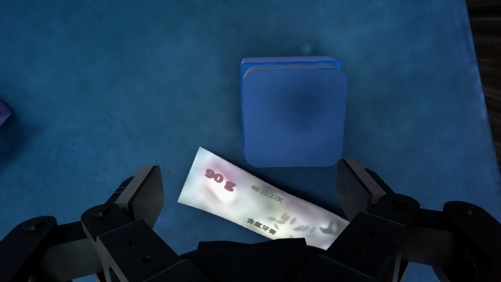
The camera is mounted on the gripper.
How far does the blue block at column 299, row 134 sit from the gripper fingertips in inches? Answer: 1.8 inches
Along the direction of approach, how far does the white toothpaste tube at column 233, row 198 lie ahead of the tips in inches? Answer: 3.1 inches
How distant is pixel column 158, row 124 from the gripper fingertips in inches? Answer: 4.4 inches
What's the distance between the gripper's fingertips and pixel column 223, row 193 in inches? Answer: 3.9 inches
What is the projected distance from the fingertips to pixel column 98, row 113 along the approach direction in inches? Answer: 3.5 inches
Gripper needs to go left or right to reach the white toothpaste tube? Answer: left
Where does pixel column 98, row 113 sit laterally compared with the fingertips in inches? Answer: 4.5 inches to the left
